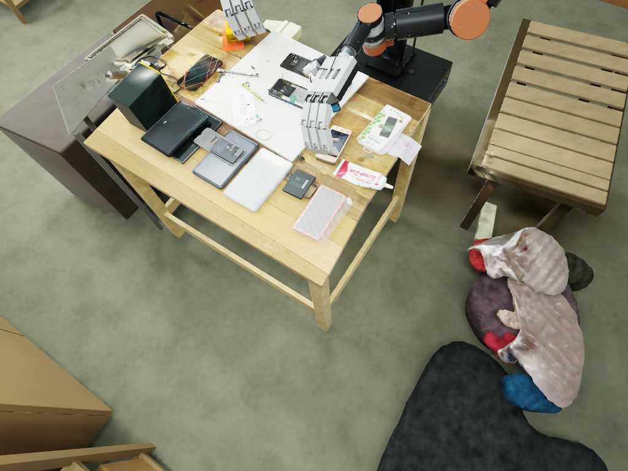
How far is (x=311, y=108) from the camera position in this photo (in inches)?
42.11

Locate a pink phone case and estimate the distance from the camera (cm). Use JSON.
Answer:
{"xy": [322, 208], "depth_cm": 113.5}

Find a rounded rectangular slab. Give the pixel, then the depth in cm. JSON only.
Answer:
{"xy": [206, 172], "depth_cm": 121.1}

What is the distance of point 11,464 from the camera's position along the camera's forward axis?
89.0 cm

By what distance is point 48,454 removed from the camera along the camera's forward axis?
3.349 ft

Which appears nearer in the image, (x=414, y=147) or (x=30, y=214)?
(x=414, y=147)

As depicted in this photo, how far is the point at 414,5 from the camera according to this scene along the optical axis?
8.474 ft

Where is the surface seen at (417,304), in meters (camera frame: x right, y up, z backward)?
(0.450, -0.300, -1.776)

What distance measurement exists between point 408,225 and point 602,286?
2.826 ft

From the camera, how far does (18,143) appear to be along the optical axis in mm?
1703

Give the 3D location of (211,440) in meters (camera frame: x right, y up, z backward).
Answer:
(-0.401, -0.801, -1.594)

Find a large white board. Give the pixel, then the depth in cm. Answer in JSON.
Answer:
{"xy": [268, 56], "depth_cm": 139.8}

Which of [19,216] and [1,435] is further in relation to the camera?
[19,216]

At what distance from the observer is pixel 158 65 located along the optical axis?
54.50 inches

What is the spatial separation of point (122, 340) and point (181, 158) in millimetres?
977

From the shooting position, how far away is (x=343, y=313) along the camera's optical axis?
177.8 cm

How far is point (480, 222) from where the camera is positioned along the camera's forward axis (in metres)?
1.890

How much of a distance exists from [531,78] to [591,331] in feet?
3.449

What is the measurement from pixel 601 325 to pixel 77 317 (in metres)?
2.264

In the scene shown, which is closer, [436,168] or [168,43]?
[168,43]

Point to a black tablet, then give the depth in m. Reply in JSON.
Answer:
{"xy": [167, 140], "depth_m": 1.246}

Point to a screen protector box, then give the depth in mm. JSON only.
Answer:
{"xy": [391, 120], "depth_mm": 1254}
